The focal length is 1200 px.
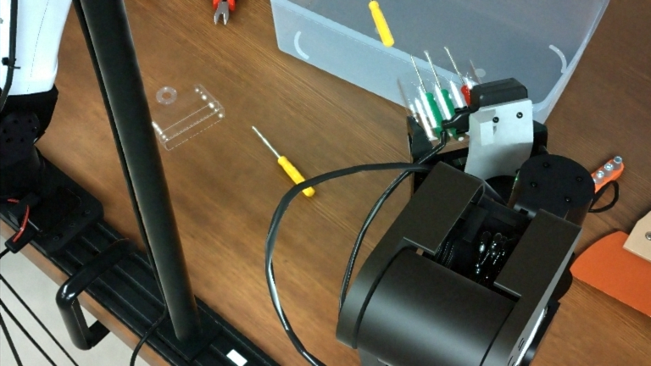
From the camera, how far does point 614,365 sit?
1077mm

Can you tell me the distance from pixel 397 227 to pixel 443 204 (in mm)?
33

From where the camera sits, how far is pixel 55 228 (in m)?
1.115

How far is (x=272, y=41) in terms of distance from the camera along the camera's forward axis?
1.288 m

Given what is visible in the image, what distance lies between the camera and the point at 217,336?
3.506ft

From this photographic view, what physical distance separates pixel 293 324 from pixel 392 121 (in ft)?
0.821

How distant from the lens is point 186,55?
4.191ft

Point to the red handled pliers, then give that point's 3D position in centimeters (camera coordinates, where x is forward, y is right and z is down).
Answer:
[224, 8], at (130.1, -11.0, -18.9)

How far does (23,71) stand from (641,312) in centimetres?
59.3

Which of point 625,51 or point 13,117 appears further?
point 625,51

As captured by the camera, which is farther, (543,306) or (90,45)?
(90,45)

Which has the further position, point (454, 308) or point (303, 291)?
point (303, 291)

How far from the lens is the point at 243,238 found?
1152 mm

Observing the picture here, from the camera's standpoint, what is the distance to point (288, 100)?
4.081 feet

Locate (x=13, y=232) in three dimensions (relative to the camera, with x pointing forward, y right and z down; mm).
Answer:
(1156, -300, 48)

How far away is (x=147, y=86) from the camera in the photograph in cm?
125.4

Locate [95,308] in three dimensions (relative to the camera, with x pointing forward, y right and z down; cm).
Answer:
(111.0, -21.3, 11.6)

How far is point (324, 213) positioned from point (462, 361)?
559 mm
